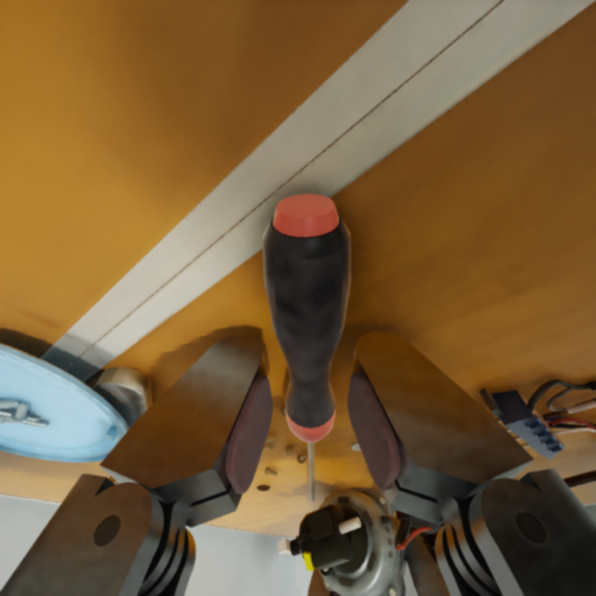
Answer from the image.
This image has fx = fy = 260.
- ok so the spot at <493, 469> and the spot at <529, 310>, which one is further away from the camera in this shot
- The spot at <529, 310>
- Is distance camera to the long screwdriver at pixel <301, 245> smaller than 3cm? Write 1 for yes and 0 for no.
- 0
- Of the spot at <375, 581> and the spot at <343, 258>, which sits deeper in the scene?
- The spot at <375, 581>
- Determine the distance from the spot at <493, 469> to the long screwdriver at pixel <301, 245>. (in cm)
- 7.0cm
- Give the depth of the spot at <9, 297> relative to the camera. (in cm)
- 10.0cm
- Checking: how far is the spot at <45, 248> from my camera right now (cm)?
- 8.6cm
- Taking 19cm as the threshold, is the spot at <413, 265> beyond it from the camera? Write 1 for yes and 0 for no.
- 0
